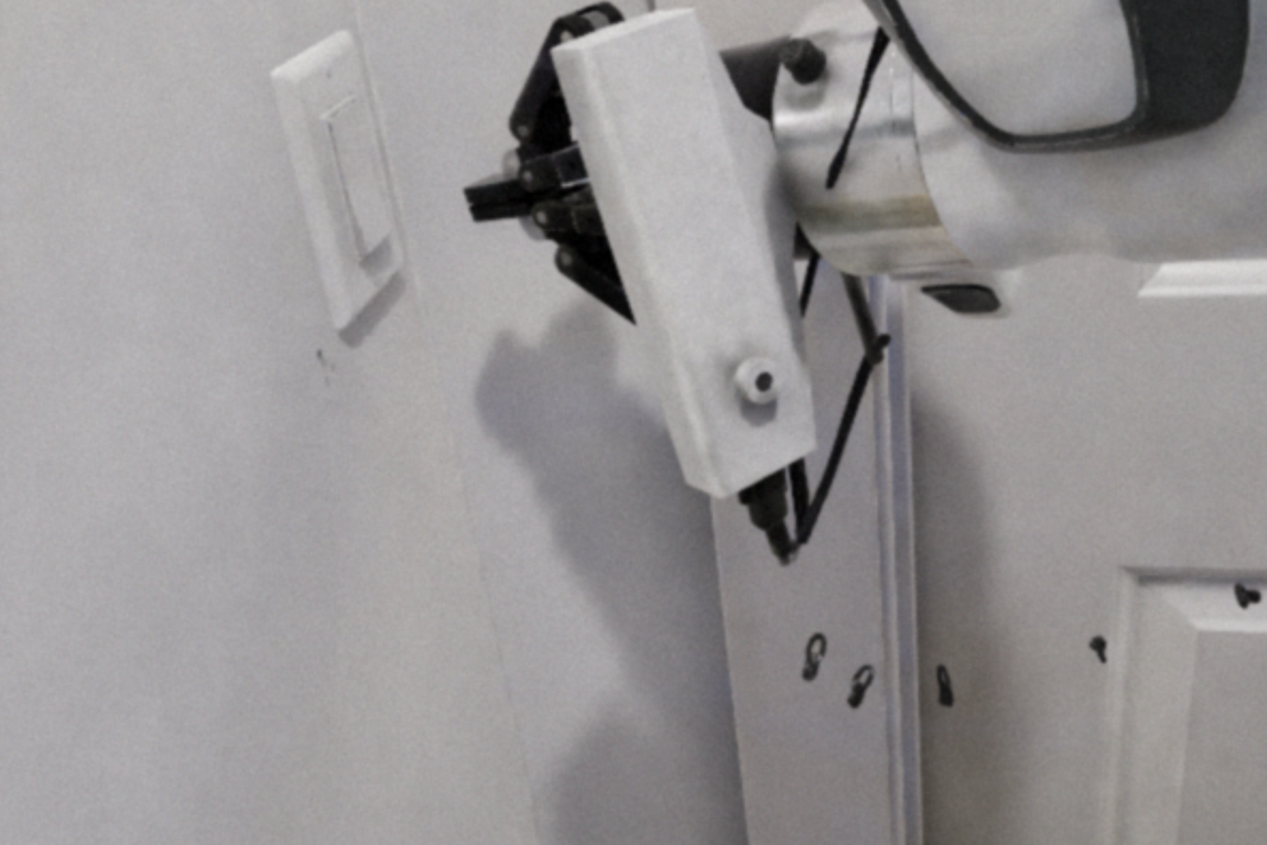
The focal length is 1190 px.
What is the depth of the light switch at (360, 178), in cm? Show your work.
Real size ≈ 6.2 cm
Opposite edges: (342, 107), (377, 245)
Size in the image = sqrt((377 - 342)^2 + (245 - 107)^2) = 142 px
Depth = focal length * real size / size in the image = 1190 * 6.2 / 142 = 52.0 cm
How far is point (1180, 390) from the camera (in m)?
0.65
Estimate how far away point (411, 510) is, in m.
0.58
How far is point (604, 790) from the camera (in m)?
0.73
